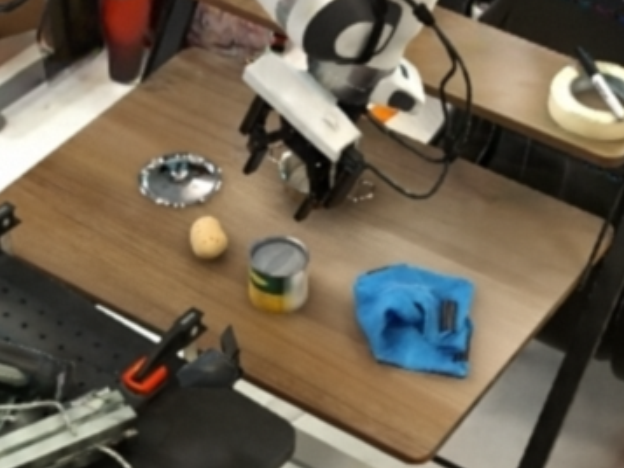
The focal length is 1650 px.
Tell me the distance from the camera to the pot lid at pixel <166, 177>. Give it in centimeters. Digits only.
197

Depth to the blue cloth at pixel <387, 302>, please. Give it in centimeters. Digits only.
174

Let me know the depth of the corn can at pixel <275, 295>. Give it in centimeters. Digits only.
178

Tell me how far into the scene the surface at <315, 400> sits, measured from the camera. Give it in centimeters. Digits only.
171

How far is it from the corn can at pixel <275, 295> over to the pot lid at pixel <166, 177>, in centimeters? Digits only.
26

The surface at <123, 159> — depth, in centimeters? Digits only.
200

